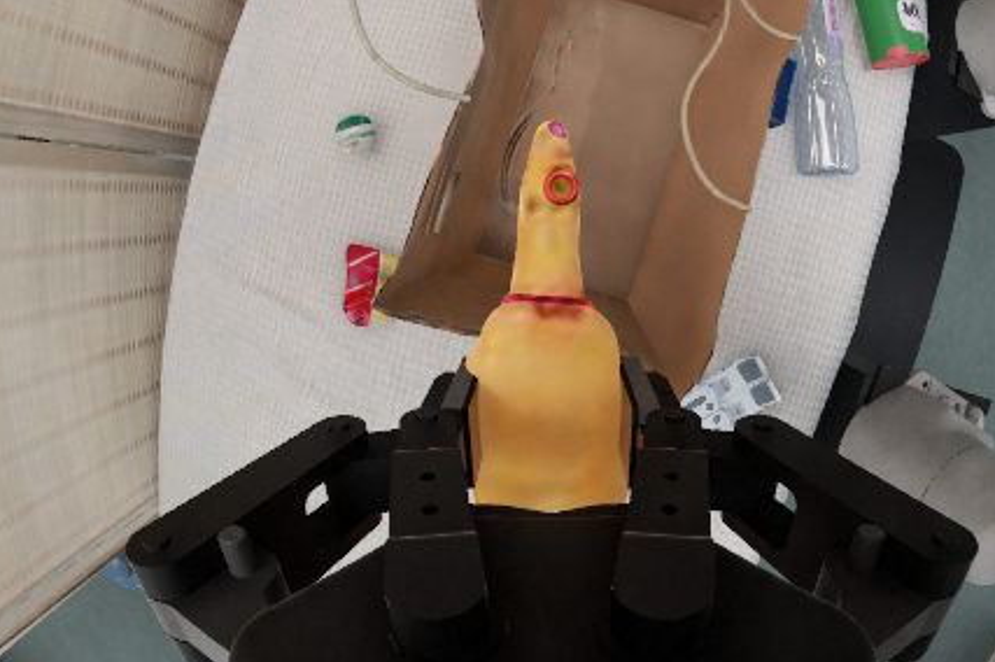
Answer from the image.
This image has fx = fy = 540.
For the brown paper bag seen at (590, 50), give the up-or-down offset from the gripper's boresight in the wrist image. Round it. 17 cm up
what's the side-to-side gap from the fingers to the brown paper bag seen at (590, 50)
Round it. 4 cm to the right
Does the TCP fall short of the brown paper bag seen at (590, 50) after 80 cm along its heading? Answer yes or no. no
